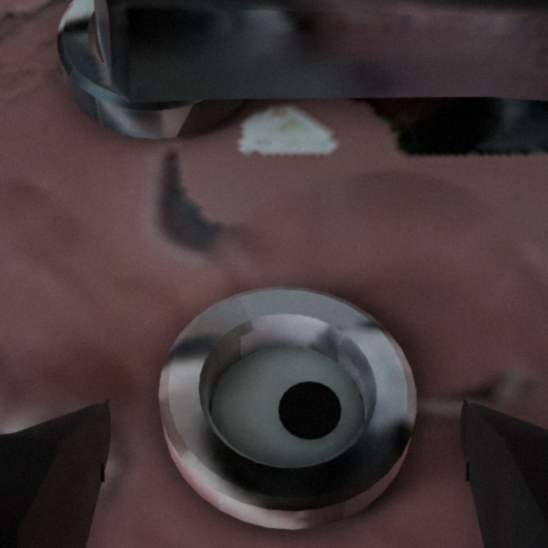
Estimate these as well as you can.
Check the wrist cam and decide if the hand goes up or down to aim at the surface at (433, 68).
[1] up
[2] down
[1] up
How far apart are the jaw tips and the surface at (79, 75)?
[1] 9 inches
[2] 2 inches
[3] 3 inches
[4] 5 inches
[3] 3 inches
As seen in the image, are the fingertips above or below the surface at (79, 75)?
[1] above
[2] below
[2] below
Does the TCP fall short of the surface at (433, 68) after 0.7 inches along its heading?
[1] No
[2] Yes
[2] Yes
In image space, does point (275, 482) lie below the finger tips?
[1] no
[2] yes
[2] yes
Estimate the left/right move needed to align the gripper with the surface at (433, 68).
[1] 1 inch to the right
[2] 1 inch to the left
[1] 1 inch to the right
